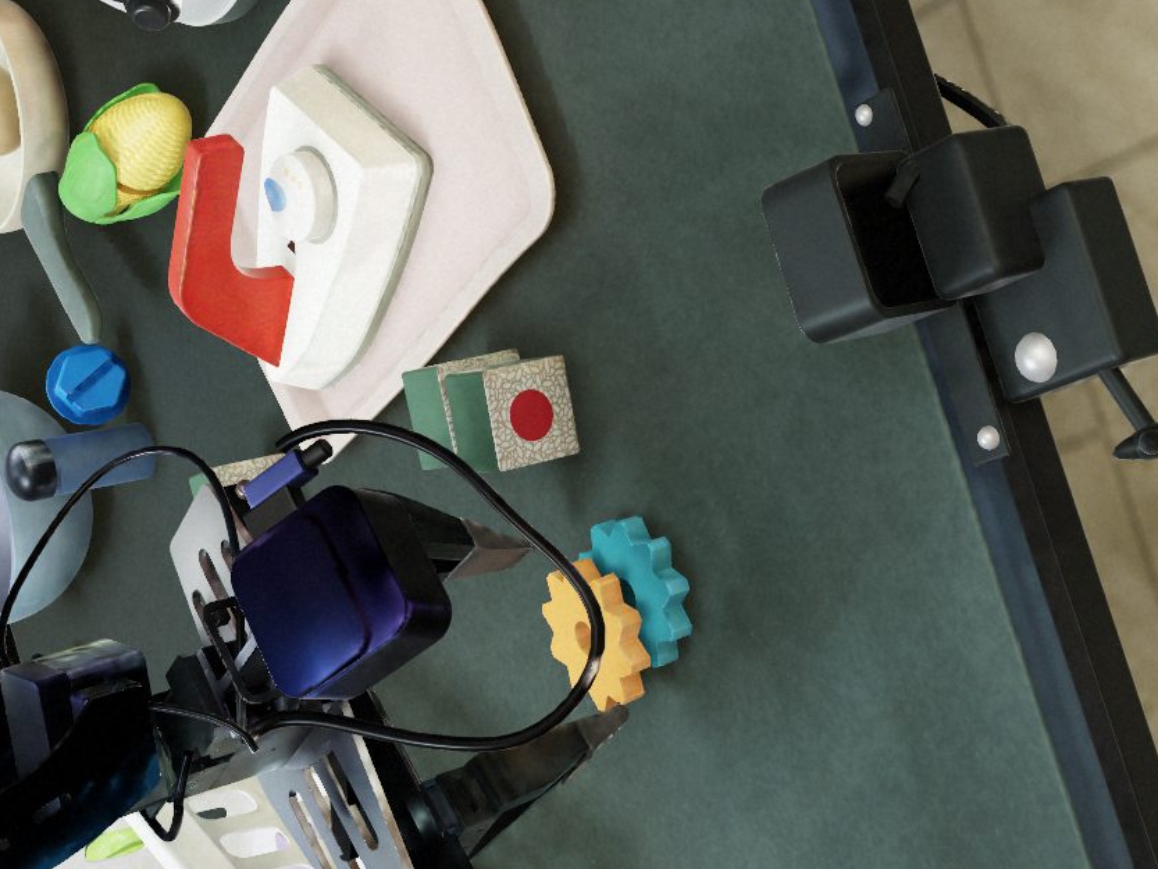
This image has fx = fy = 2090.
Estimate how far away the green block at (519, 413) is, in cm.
72.5
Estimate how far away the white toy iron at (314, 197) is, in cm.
80.3
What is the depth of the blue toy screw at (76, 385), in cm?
94.5
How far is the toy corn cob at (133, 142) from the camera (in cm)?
92.4
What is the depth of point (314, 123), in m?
0.776
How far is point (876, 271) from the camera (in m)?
0.565
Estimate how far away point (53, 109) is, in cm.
97.6
